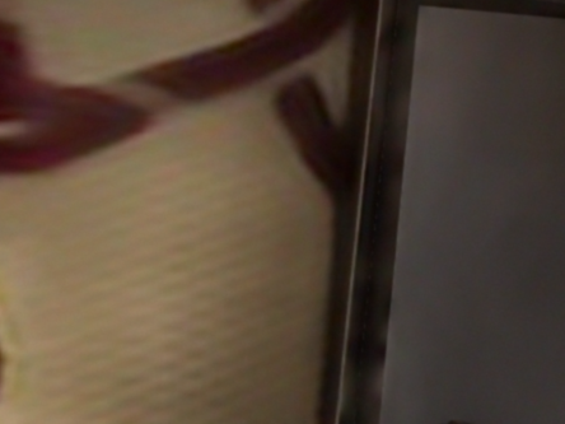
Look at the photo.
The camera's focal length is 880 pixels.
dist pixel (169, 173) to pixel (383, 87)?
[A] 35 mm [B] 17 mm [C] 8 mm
A
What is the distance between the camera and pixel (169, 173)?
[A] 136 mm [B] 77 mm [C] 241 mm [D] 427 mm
A
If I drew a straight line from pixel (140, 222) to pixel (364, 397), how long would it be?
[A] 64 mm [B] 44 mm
B
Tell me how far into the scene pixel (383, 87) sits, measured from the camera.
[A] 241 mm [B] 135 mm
B
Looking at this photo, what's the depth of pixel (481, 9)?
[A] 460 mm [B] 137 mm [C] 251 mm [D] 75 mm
B
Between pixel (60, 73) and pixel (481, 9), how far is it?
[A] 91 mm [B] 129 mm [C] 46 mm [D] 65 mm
D
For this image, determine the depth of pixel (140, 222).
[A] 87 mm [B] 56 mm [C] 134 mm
C
